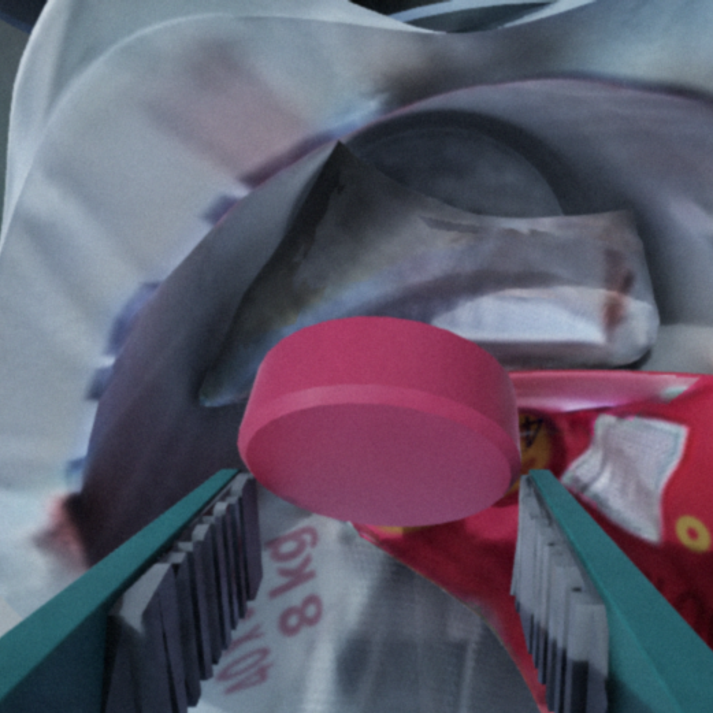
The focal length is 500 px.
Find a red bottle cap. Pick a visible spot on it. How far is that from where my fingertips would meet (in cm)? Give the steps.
Where the fingertips would meet: at (385, 527), depth ≈ 10.3 cm
Red bottle cap: at (308, 430), depth ≈ 8.2 cm
Ahead = object depth − fingertip depth = 8.2 − 10.3 = -2.1 cm
Right of the fingertips ≈ -1.1 cm
Down from the fingertips ≈ -2.1 cm
Straight-line distance = √(ahead² + right² + down²) = √((-2.1)² + (-1.1)² + (-2.1)²) = 3.2 cm
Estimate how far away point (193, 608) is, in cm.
7.3
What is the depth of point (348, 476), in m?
0.095
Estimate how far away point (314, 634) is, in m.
0.185
